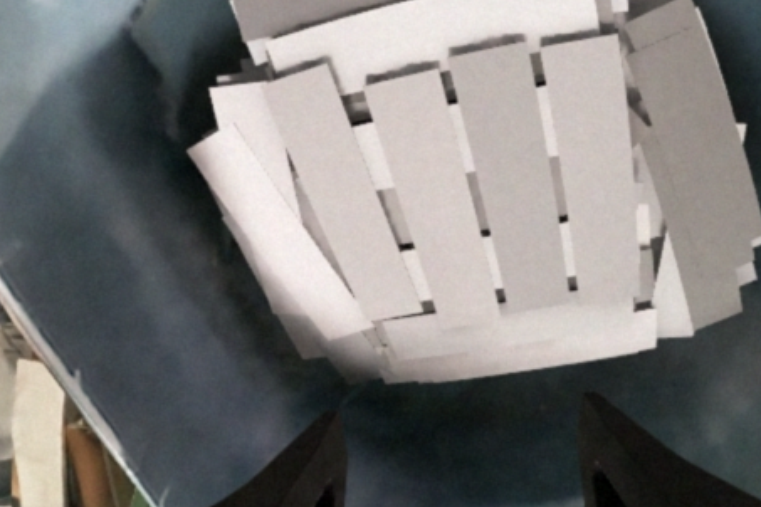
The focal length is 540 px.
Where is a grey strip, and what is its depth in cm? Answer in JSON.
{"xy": [603, 262], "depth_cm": 28.7}
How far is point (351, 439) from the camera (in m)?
0.356
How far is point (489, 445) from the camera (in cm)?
36.4
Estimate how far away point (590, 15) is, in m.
0.225
